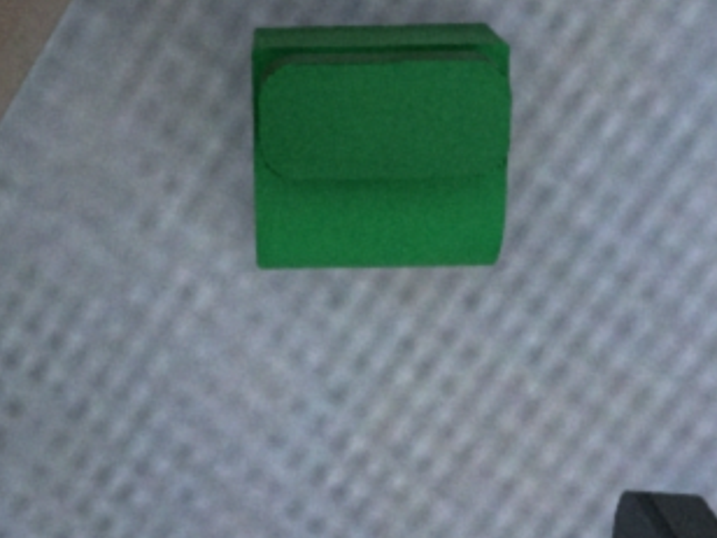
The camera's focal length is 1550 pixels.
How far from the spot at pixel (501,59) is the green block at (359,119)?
40 millimeters
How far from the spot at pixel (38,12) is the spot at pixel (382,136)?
94 millimeters
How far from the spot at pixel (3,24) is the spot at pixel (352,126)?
114 millimeters
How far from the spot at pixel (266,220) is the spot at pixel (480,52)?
66 millimeters
